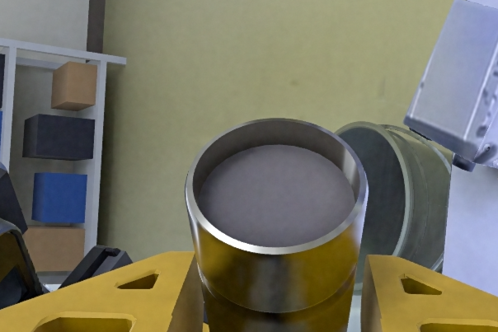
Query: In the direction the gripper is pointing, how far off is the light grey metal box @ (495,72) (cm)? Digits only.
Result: 19.8
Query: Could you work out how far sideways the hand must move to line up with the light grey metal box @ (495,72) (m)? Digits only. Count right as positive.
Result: 0.093
